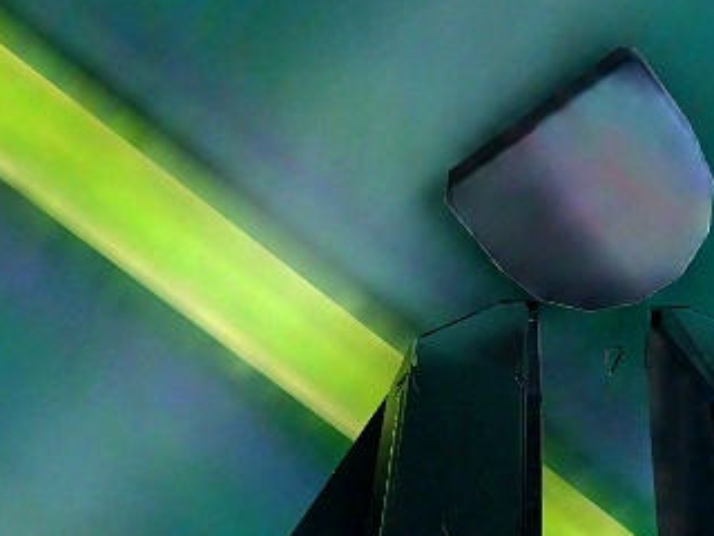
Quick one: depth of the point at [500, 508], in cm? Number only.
6.4
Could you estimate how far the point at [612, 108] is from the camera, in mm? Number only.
94
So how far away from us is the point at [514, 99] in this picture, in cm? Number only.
10.1
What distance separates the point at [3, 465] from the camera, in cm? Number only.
11.9
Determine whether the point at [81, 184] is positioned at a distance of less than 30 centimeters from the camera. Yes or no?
Yes
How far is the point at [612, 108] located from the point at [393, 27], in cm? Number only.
1.8
